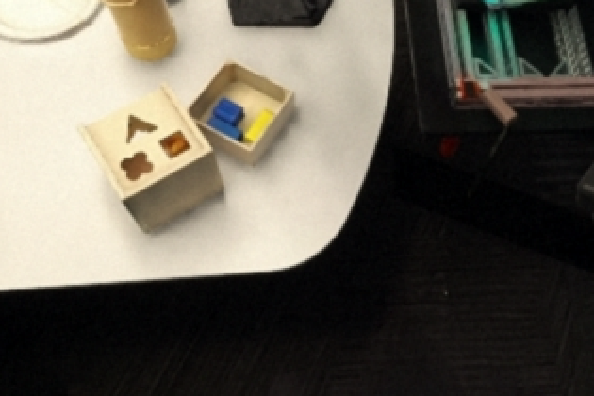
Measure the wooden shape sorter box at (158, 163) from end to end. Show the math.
Real size: about 18.4 cm
Edges: (124, 105), (186, 209)
Size in the image = sqrt((186 - 124)^2 + (209 - 105)^2) = 121 px
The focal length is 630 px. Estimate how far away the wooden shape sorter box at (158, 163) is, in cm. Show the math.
Distance from the camera = focal length * real size / size in the image = 630 * 18.4 / 121 = 95.8 cm
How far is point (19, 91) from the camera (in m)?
1.06
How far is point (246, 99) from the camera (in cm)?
109.8
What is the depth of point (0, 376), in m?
1.54
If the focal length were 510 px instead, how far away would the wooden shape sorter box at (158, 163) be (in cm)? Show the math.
Distance from the camera = focal length * real size / size in the image = 510 * 18.4 / 121 = 77.6 cm
